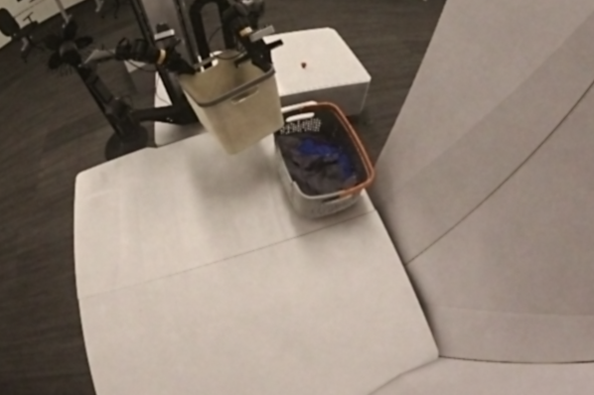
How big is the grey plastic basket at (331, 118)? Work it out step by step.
Actual size ≈ 40.4 cm
Edges: (298, 106), (342, 209)
Size in pixels = √((342 − 298)² + (209 − 106)²) = 112 px
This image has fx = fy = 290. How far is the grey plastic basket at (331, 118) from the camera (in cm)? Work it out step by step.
Depth = focal length × actual size / size in pixels = 290 × 40.4 / 112 = 104.6 cm
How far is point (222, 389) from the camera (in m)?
0.76
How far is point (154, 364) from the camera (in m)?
0.79
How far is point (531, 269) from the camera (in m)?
0.44
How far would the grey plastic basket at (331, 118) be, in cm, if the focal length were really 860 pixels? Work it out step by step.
Depth = focal length × actual size / size in pixels = 860 × 40.4 / 112 = 310.2 cm
